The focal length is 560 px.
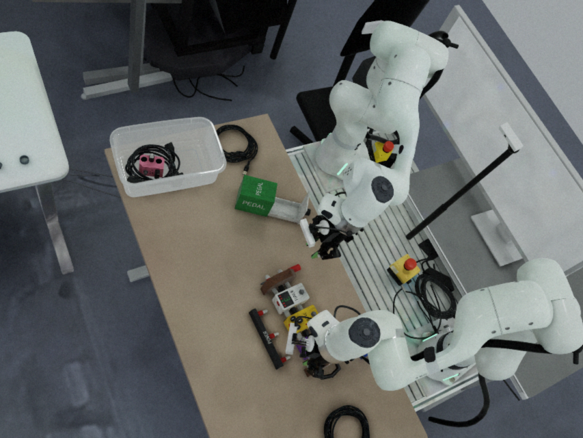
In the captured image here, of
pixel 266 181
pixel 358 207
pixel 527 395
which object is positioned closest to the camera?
pixel 358 207

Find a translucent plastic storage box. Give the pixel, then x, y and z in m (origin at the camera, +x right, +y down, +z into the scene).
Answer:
(193,153), at (-0.331, -0.219, 1.862)

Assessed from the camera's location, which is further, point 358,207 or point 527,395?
point 527,395

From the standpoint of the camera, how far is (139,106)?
2.916 meters

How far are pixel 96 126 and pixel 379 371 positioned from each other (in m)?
2.086

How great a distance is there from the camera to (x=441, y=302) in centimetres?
205.0

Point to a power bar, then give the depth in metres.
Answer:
(270, 347), 1.618 metres

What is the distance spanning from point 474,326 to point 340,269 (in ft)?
2.074

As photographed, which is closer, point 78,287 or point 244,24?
point 78,287

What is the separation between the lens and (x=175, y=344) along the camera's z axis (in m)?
1.572

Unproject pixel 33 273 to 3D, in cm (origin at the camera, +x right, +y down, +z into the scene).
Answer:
(-112.3, 23.7, 239.5)

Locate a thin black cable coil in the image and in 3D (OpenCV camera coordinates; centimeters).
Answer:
(250,139), at (-14.4, -27.7, 194.8)

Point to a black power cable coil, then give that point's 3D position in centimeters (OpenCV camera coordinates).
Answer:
[132,159], at (-50.5, -18.7, 175.1)

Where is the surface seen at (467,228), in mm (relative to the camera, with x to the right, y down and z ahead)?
(676, 35, 2156)

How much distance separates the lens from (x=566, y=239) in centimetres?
186.6

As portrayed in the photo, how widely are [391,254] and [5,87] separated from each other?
4.775ft

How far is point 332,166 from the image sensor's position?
2098 millimetres

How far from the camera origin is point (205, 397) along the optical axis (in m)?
1.531

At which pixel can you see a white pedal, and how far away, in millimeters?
(284, 300), 1665 millimeters

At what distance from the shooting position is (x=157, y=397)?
232.0 centimetres

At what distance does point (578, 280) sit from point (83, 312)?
2.028 metres

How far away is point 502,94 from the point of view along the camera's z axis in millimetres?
1961
